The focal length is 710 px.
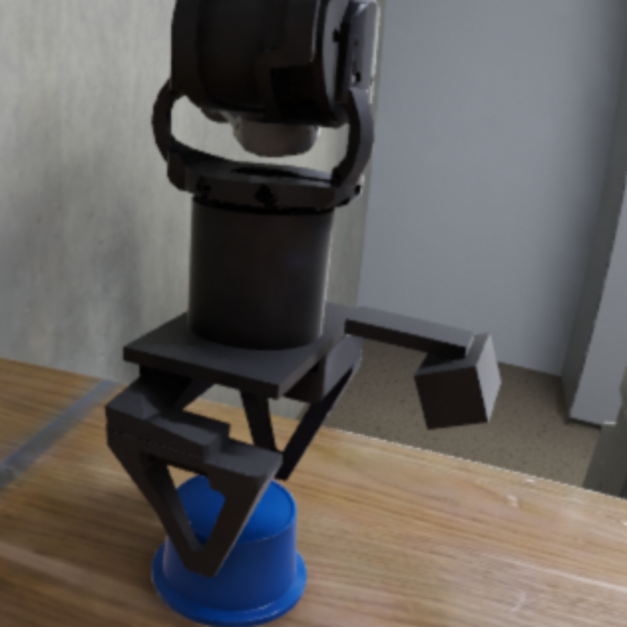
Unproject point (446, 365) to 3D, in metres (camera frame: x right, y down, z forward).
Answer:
(0.050, 0.018, 0.261)

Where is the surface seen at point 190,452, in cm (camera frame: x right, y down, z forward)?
(-4.4, 5.0, 24.7)

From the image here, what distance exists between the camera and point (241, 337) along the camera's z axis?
27.3 cm

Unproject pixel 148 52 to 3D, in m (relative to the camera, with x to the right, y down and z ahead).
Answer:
(-0.226, -0.388, 0.973)

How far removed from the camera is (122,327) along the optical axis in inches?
40.66

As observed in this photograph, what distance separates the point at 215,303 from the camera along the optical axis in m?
0.272

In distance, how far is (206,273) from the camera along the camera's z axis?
0.272 meters

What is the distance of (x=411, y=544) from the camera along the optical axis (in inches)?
15.44

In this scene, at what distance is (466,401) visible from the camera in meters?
0.255

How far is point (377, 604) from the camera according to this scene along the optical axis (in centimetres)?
34.0

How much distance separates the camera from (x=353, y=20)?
0.776 ft

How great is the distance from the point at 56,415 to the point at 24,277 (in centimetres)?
33.7

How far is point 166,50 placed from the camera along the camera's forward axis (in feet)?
3.366
